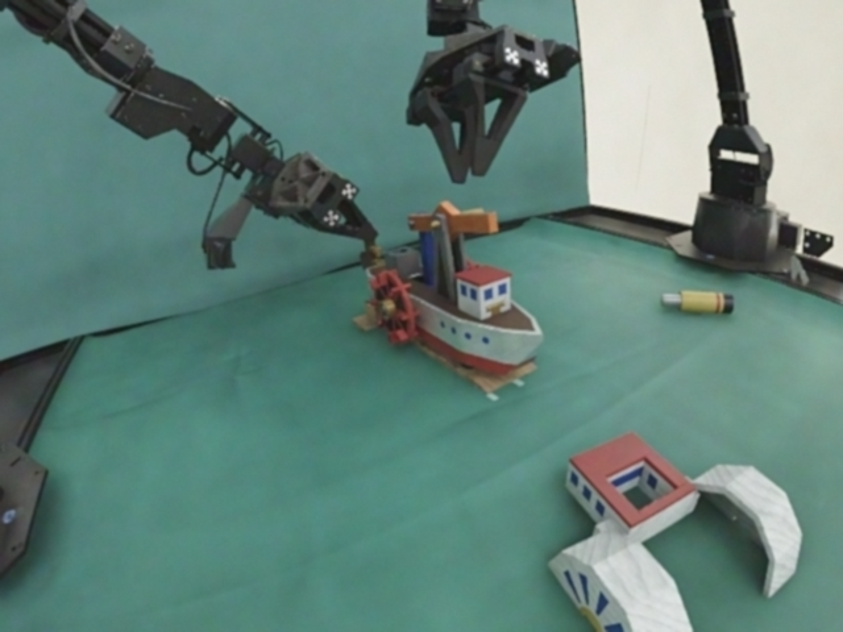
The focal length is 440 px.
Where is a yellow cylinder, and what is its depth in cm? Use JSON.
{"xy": [682, 300], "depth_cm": 40.3}
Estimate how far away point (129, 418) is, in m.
0.329
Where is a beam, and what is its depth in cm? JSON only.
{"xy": [488, 221], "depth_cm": 29.7}
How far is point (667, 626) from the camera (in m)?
0.118
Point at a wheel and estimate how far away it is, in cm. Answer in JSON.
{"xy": [401, 303], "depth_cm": 37.7}
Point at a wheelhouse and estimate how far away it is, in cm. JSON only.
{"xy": [497, 289], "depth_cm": 32.5}
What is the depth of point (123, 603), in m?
0.162
